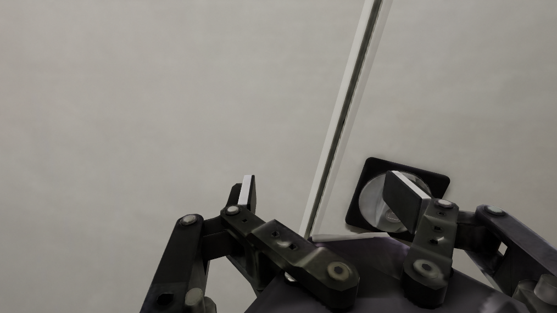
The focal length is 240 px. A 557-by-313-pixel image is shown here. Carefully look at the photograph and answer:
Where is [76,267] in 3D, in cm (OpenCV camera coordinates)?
(-34.7, 19.1, 40.8)

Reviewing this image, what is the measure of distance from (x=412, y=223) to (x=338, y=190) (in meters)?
0.149

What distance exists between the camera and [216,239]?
4.14 inches

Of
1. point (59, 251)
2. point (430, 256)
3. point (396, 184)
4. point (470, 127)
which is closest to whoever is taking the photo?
point (430, 256)

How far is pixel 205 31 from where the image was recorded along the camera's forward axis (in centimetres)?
25.1

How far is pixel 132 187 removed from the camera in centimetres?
33.3

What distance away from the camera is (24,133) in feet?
1.116

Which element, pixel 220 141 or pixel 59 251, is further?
pixel 59 251

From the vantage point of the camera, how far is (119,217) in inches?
13.96

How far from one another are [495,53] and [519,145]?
9.2 centimetres

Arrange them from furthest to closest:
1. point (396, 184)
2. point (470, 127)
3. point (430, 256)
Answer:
point (470, 127)
point (396, 184)
point (430, 256)

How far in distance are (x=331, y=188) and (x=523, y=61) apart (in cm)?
20.6

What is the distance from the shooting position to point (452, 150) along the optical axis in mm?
240

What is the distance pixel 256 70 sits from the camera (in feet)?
0.830

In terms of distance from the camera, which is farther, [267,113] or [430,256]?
[267,113]

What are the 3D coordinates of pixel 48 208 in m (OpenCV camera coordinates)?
(-0.367, 0.083, 0.378)

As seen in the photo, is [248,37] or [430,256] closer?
[430,256]

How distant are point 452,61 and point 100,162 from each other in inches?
17.04

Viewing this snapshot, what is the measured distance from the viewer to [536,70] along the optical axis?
20.8cm

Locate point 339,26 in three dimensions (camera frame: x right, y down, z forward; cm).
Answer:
(5.8, -12.4, 22.6)

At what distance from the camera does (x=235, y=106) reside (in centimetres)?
26.9

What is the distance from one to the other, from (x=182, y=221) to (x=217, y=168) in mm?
198

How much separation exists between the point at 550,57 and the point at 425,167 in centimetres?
13.2
